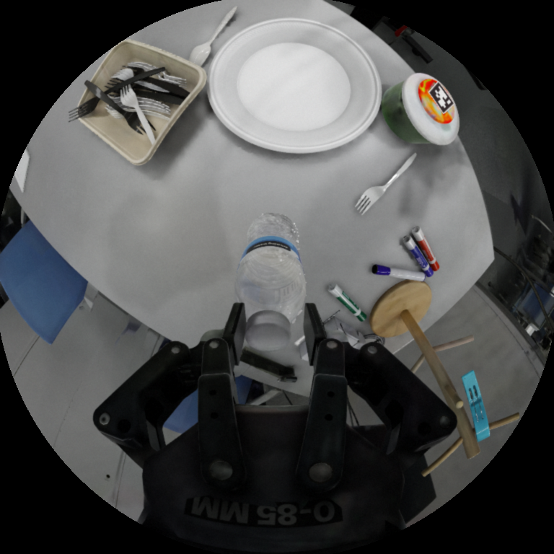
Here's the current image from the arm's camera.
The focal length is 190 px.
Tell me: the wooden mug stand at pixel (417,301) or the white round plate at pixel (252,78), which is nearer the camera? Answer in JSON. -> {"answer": "white round plate"}
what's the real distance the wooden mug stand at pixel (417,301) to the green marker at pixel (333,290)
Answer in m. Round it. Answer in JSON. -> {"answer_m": 0.21}
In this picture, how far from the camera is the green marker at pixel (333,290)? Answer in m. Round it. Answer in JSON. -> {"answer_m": 0.32}
